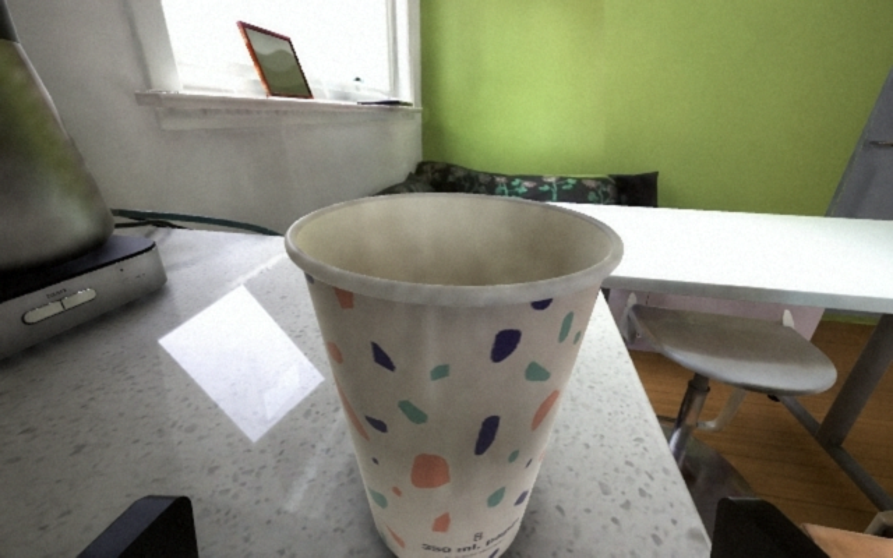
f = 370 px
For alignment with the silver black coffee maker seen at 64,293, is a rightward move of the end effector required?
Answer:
nope
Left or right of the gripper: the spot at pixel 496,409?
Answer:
right
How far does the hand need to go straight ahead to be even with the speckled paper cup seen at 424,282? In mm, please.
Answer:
82 mm
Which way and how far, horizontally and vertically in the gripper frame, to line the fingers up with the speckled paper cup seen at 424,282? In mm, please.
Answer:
8 mm left, 26 mm up
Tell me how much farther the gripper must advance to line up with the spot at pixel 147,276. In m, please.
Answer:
0.223 m
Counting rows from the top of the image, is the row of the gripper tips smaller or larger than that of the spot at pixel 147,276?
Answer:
larger
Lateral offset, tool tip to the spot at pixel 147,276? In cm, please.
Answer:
23.6 cm left
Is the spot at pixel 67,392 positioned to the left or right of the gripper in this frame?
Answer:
left
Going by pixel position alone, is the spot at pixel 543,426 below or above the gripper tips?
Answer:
above
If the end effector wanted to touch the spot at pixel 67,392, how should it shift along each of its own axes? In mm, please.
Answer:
202 mm left, 42 mm down, 116 mm forward
